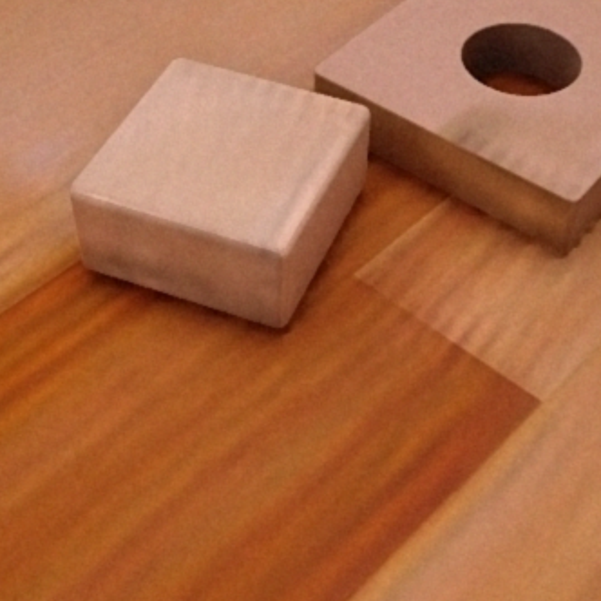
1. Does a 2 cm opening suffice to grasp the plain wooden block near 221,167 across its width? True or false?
False
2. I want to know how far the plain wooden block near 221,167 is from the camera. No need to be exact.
About 14 cm
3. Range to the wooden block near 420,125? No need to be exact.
About 15 cm
